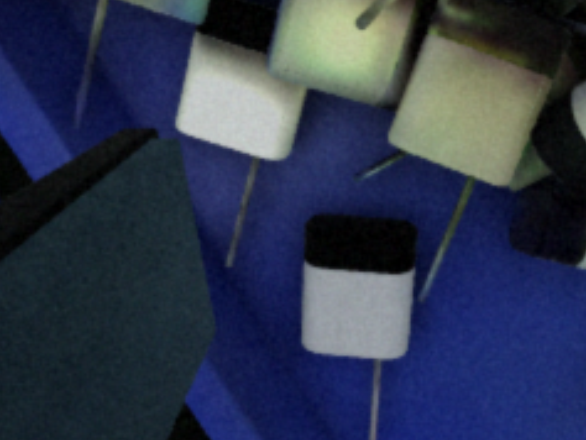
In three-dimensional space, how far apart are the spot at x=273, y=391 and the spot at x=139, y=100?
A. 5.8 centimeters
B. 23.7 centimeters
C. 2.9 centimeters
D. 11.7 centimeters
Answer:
D
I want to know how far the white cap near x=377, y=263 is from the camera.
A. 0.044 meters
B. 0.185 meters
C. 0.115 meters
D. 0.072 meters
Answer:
B
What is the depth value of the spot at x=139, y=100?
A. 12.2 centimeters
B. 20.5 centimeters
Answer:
B
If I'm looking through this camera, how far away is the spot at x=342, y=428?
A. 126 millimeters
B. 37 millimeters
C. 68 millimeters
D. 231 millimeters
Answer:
D
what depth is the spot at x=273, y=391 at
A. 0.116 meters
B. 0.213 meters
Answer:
B
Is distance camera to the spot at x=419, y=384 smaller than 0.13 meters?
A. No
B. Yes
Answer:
A
